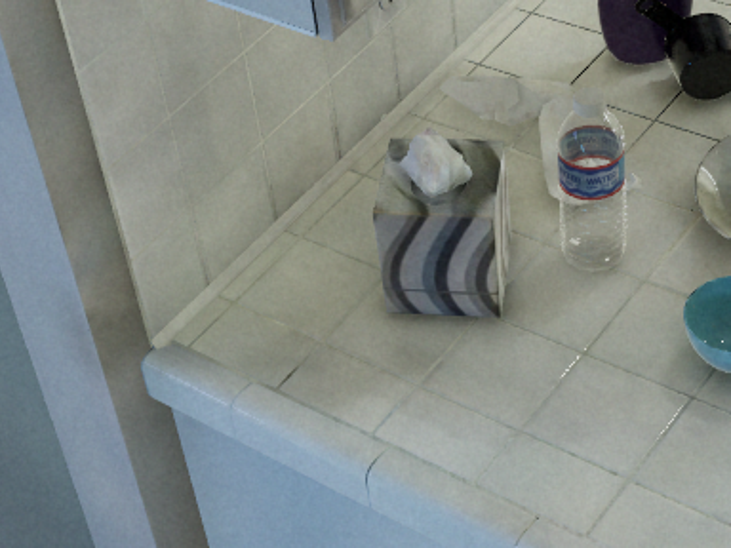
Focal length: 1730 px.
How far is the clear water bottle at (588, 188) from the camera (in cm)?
160.3
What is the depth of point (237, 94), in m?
1.68
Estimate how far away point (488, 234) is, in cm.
159.5
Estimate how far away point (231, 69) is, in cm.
165.7
